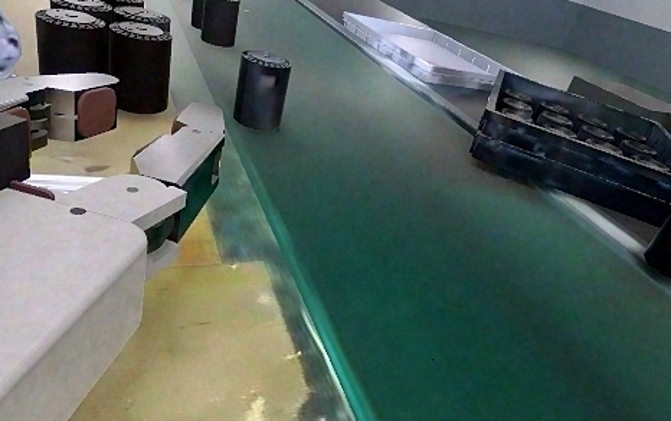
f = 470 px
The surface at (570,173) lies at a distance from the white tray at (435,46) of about 84 centimeters.
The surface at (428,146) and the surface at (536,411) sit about 44 centimeters from each other.
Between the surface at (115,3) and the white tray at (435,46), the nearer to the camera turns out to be the surface at (115,3).
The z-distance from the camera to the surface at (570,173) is 62 centimeters.
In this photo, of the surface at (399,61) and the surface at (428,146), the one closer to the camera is the surface at (428,146).
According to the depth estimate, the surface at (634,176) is 59 centimeters from the camera.
